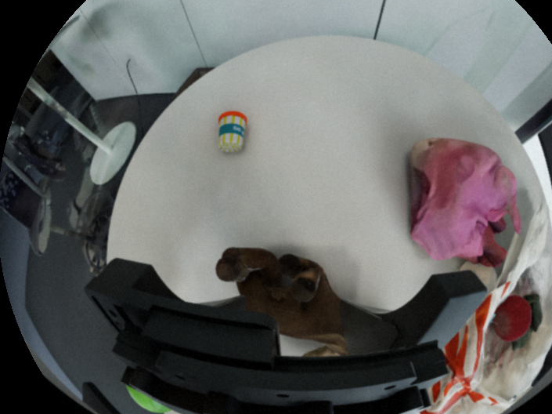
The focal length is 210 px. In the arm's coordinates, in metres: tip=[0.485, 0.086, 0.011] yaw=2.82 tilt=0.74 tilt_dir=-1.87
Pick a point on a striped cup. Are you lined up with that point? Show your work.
Striped cup: at (227, 124)
Where the gripper would land, going straight down: (294, 296)
Error right in the image ≈ -0.101 m
Error up in the image ≈ 0.213 m
Image right, in the arm's axes = (cos(yaw), sin(yaw)) = (cos(2.82), sin(2.82)) = (-0.949, 0.316)
Image up, in the arm's axes = (-sin(yaw), cos(yaw)) = (-0.316, -0.949)
Move = error right * image right + error up * image up = -0.101 * (-0.949, 0.316) + 0.213 * (-0.316, -0.949) = (0.029, -0.234) m
Target = tip + move = (0.485, 0.086) + (0.029, -0.234) = (0.514, -0.148) m
Length of the move = sqrt(0.029^2 + (-0.234)^2) = 0.236 m
Lined up (within 0.02 m)? 0.236 >= 0.02, so no
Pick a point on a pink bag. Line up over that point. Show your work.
Pink bag: at (454, 206)
Where the gripper would land, going straight down: (294, 296)
Error right in the image ≈ 0.163 m
Error up in the image ≈ 0.084 m
Image right, in the arm's axes = (cos(yaw), sin(yaw)) = (cos(2.82), sin(2.82)) = (-0.949, 0.316)
Image up, in the arm's axes = (-sin(yaw), cos(yaw)) = (-0.316, -0.949)
Move = error right * image right + error up * image up = 0.163 * (-0.949, 0.316) + 0.084 * (-0.316, -0.949) = (-0.181, -0.028) m
Target = tip + move = (0.485, 0.086) + (-0.181, -0.028) = (0.304, 0.058) m
Length of the move = sqrt((-0.181)^2 + (-0.028)^2) = 0.183 m
Already lined up (within 0.02 m)? 0.183 >= 0.02, so no
